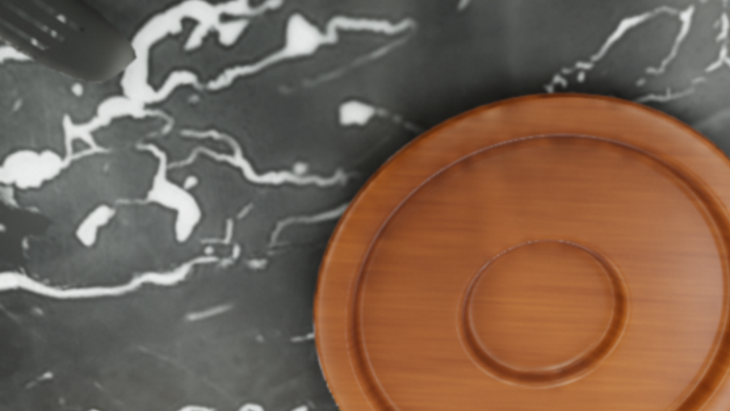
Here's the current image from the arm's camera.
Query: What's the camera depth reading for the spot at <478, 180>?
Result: Somewhere near 195 mm.
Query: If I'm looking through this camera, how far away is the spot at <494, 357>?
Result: About 217 mm.
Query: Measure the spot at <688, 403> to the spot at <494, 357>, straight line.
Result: roughly 51 mm
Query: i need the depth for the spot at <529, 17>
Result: I'd say 188 mm.
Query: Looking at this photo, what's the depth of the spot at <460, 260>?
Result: Roughly 203 mm.
